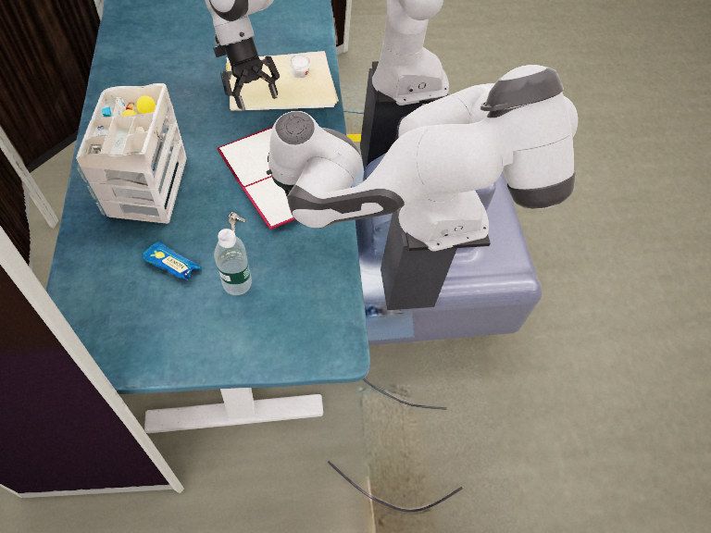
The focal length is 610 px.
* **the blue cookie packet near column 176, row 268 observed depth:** 1.37 m.
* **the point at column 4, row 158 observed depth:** 1.95 m.
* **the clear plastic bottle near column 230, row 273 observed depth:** 1.28 m.
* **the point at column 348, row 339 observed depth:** 1.35 m.
